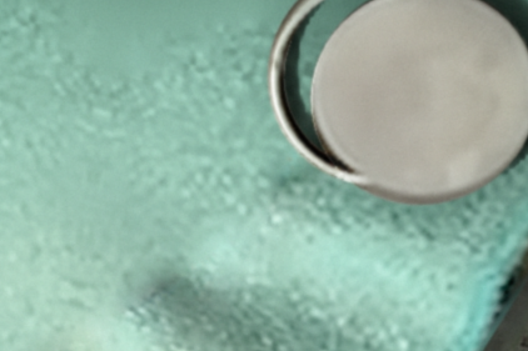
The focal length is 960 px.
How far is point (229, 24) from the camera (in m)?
0.173
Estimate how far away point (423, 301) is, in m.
0.188
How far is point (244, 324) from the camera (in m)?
0.199
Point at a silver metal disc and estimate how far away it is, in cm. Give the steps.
Position in the image: (422, 64)
Edge pixels: (280, 24), (524, 143)
Apparent size = sqrt((524 - 280)^2 + (143 - 24)^2) = 271 px
Real size ≈ 4.7 cm
Depth = focal length * real size / apparent size = 960 * 4.7 / 271 = 16.6 cm
